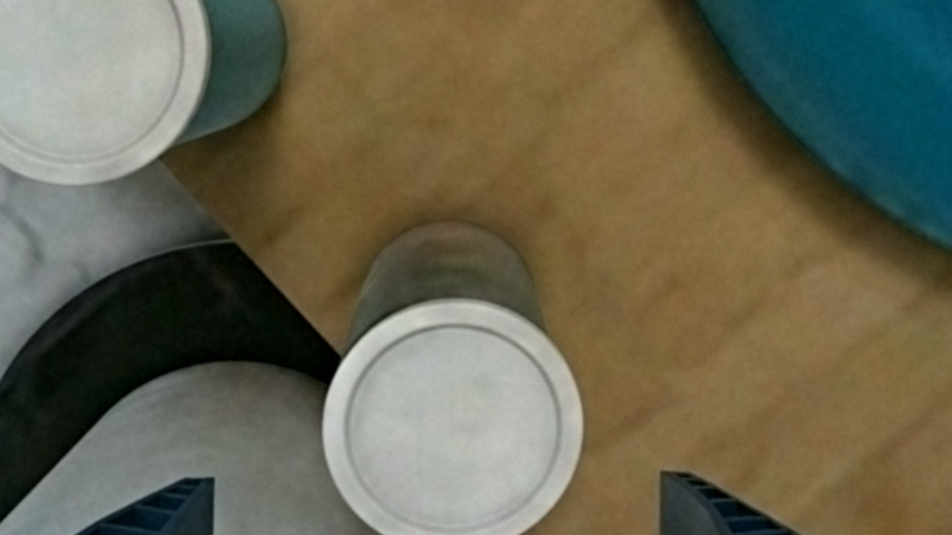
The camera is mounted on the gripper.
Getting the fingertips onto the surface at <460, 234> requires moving 0.004 m to the right, 0.019 m up and 0.093 m forward.
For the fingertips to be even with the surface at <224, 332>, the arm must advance 0.233 m.
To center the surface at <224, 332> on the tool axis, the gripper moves 0.074 m to the left and 0.041 m down.
